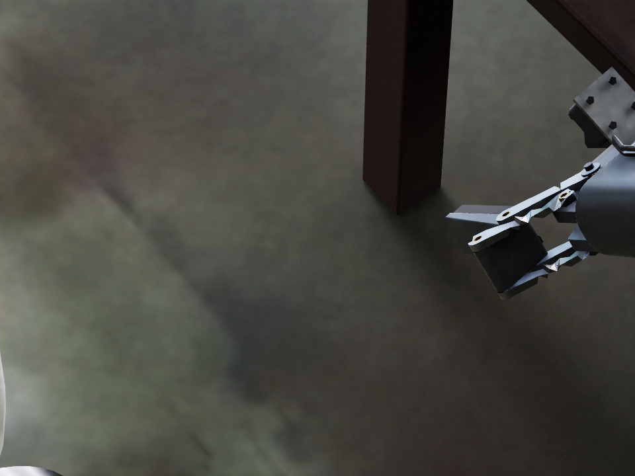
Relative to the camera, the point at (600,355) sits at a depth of 2.64 meters.
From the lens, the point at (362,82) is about 2.79 meters away.
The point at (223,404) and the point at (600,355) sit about 0.32 meters from each other.
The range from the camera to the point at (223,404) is 2.61 meters.
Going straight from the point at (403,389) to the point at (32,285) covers 0.33 meters.
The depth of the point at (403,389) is 2.62 meters.
